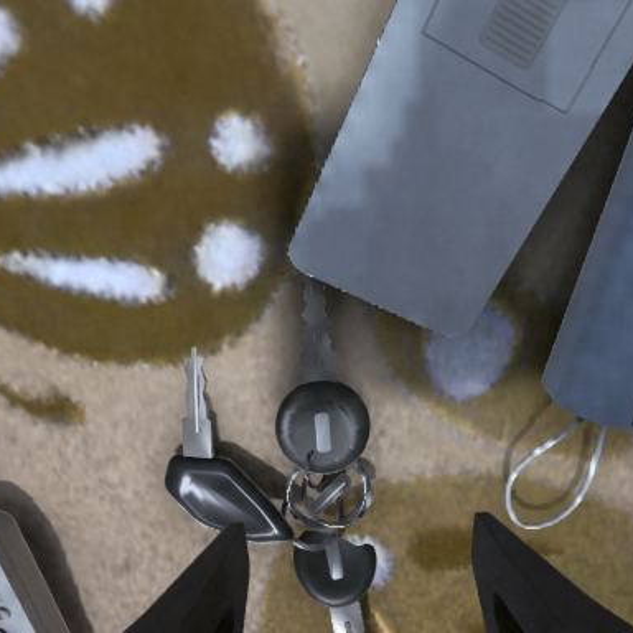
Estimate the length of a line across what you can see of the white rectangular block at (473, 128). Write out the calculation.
Real size ≈ 4.9 cm
Endpoints: (367, 64), (560, 181)
Apparent size = √((560 − 367)² + (181 − 64)²) = 226 px
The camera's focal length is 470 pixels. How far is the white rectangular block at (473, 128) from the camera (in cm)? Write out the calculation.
Distance from the camera = focal length × real size / apparent size = 470 × 4.9 / 226 = 10.2 cm
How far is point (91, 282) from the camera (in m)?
0.130
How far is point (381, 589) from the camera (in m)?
0.169
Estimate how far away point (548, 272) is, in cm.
13.5
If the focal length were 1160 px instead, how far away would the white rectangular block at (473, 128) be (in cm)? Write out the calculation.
Distance from the camera = focal length × real size / apparent size = 1160 × 4.9 / 226 = 25.2 cm
